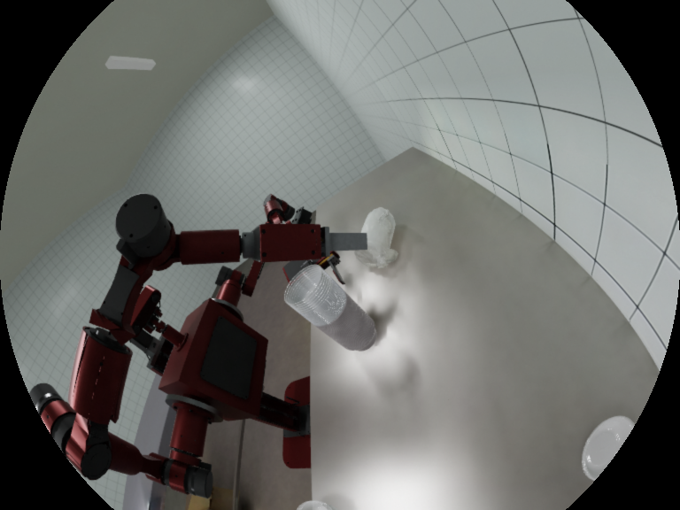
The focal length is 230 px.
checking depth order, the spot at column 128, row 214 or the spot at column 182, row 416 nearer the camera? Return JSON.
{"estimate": "spot at column 128, row 214"}

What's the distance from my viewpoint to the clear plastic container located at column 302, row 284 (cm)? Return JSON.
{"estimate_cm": 54.7}

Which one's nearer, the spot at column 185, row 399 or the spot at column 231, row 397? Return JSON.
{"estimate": "spot at column 185, row 399"}

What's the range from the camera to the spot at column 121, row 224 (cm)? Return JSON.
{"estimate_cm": 16.7}

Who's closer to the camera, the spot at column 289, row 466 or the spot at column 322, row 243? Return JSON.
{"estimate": "spot at column 322, row 243"}

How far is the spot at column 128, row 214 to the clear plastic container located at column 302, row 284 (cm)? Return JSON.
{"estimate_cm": 41.2}

